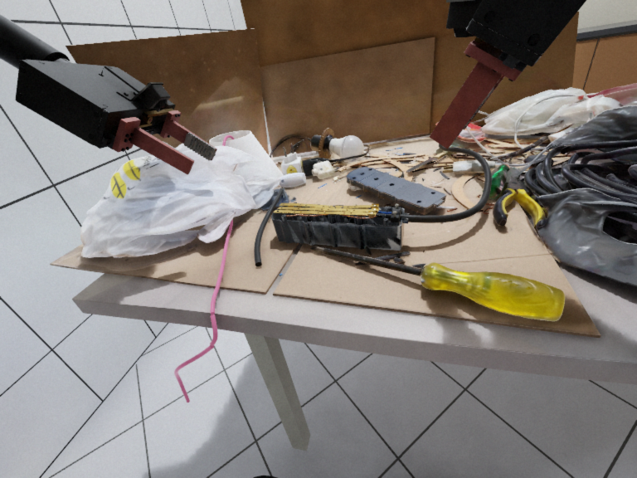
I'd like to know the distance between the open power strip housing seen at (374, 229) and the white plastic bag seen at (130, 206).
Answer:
Straight-line distance, the open power strip housing seen at (374, 229) to the white plastic bag seen at (130, 206): 34.5 centimeters.
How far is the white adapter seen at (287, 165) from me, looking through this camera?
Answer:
The image puts the white adapter seen at (287, 165) at a depth of 57.4 centimeters.
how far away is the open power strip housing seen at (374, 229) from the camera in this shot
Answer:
The distance from the camera to the open power strip housing seen at (374, 229) is 34.2 centimeters.
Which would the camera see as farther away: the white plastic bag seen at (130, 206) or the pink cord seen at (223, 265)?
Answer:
Of the pair the white plastic bag seen at (130, 206) and the pink cord seen at (223, 265), the one farther out is the white plastic bag.
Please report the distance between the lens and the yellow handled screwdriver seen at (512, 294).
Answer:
The range from the camera to the yellow handled screwdriver seen at (512, 294) is 23.2 centimeters.
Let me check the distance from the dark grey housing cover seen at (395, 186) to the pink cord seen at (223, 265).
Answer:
The distance separating the dark grey housing cover seen at (395, 186) and the pink cord seen at (223, 265) is roughly 27.5 centimeters.
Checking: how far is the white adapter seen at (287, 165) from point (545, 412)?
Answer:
The actual distance between the white adapter seen at (287, 165) and point (545, 412) is close to 103.2 centimeters.
